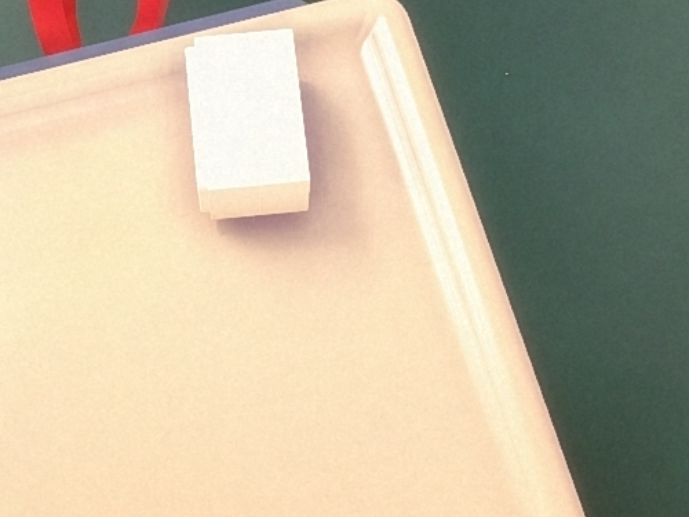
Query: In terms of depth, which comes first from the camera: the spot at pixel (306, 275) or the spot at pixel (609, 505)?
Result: The spot at pixel (306, 275).
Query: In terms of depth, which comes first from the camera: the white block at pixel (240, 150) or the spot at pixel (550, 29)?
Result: The white block at pixel (240, 150).
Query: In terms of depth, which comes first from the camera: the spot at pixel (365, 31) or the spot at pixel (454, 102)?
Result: The spot at pixel (365, 31).
